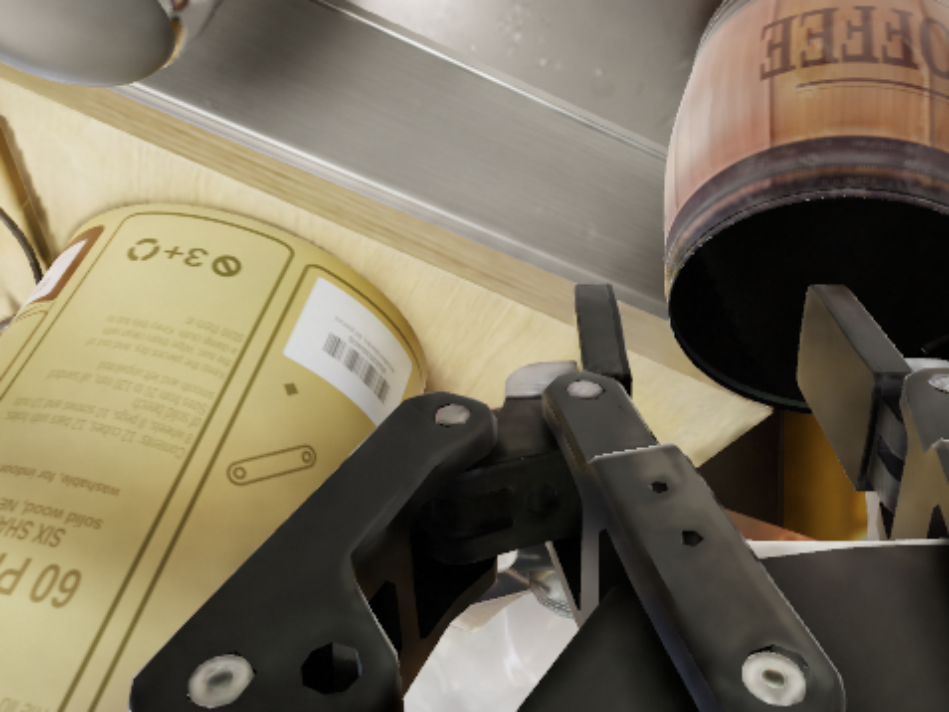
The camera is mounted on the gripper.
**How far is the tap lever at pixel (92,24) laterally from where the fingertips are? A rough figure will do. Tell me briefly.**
Around 12 cm left.

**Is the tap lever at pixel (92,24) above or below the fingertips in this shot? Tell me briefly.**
In the shot, the tap lever at pixel (92,24) is above the fingertips.

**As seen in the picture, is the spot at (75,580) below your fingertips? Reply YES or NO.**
YES.

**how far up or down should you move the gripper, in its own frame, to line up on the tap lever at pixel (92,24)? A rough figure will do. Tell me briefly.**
Shift 5 cm up.

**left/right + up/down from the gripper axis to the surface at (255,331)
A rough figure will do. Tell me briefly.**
Go 14 cm left and 8 cm down.

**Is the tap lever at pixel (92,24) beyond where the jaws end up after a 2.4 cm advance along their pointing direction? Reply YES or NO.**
YES

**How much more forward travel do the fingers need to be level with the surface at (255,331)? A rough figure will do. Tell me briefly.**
16 cm more.

